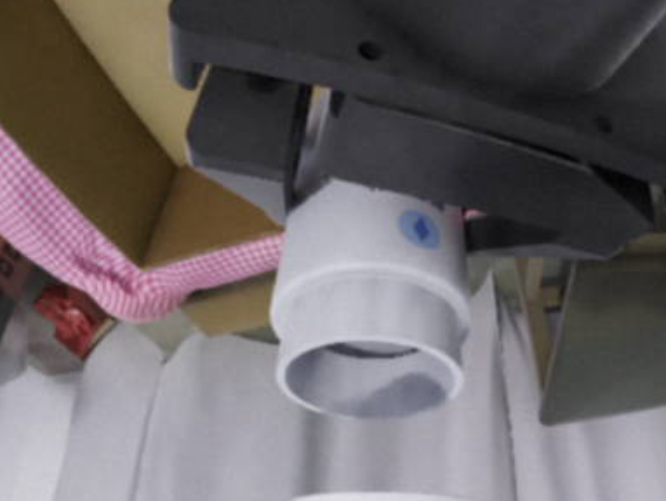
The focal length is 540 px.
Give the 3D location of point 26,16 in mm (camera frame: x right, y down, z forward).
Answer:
(-205, -153, 295)

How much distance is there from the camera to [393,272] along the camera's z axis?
0.11m

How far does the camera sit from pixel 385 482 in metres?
1.15

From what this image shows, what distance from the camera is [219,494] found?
1.17m

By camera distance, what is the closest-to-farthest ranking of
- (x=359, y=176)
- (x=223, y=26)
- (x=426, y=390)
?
(x=223, y=26)
(x=359, y=176)
(x=426, y=390)

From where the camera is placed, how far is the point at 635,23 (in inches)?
2.55

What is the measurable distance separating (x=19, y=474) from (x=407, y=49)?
203.1 cm

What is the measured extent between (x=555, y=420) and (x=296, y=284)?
2.920 feet

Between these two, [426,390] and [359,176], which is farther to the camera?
[426,390]

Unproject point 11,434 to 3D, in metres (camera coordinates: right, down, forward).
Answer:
(-1.158, 0.623, 1.604)

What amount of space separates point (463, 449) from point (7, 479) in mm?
1544

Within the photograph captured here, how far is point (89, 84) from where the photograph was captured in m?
0.35

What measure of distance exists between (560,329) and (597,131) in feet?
2.23

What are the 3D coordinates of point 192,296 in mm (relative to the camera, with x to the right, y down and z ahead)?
(-296, 94, 1100)

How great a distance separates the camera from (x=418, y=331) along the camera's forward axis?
0.11 metres

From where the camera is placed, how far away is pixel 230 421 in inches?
51.07

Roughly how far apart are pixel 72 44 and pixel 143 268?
0.552ft

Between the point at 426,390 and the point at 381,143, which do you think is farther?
the point at 426,390

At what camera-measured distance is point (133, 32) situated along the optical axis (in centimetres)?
33.8

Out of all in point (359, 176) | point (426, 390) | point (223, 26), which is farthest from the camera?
point (426, 390)

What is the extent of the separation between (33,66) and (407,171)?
0.31 metres

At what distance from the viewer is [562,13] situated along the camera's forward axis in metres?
0.06
